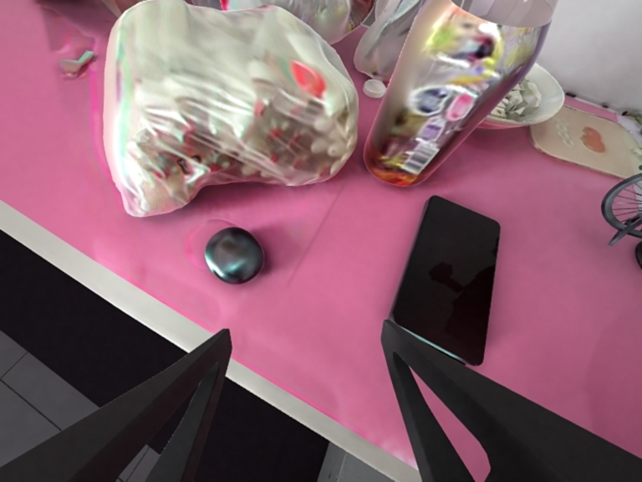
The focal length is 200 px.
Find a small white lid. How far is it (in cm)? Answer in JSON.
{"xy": [374, 86], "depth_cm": 32.2}
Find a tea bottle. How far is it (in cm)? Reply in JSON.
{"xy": [423, 125], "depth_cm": 17.1}
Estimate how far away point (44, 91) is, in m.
0.279
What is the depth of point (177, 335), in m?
0.172
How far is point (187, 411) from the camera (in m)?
0.079
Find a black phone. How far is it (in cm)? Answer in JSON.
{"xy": [449, 294], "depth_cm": 18.4}
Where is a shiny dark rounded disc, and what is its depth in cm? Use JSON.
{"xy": [241, 264], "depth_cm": 17.9}
